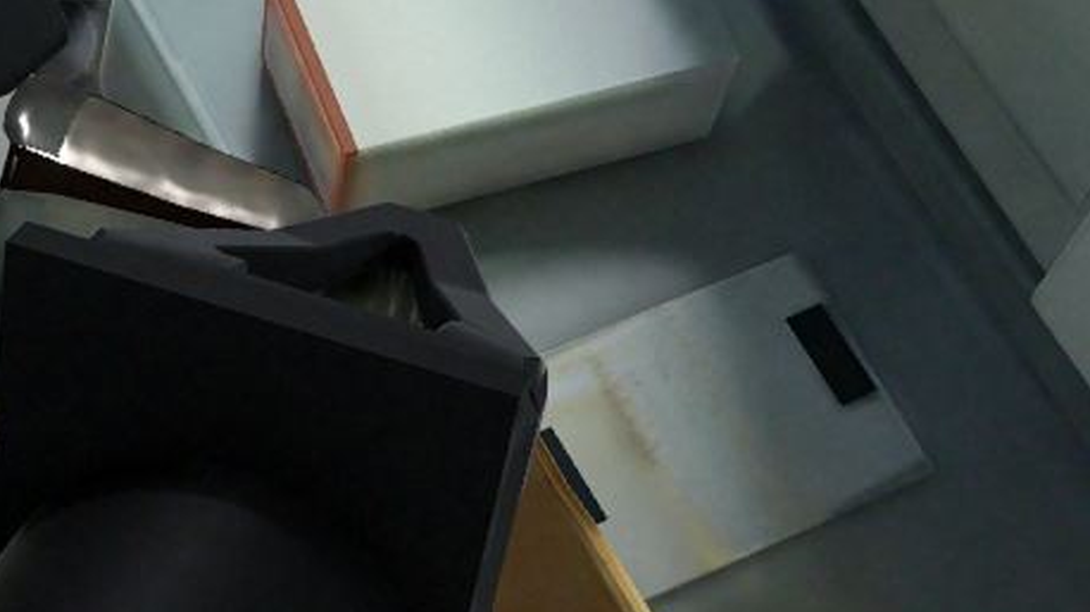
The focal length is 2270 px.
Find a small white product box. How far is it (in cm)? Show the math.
Pixel: (624, 41)
Edges: (281, 102), (718, 10)
Apparent span = √((718 − 281)² + (102 − 10)²) = 447 px
True span ≈ 15.8 cm
Distance from the camera = focal length × true span / apparent span = 2270 × 15.8 / 447 = 80.2 cm
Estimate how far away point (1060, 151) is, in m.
0.782
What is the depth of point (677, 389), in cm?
79.4
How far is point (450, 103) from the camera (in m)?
0.769
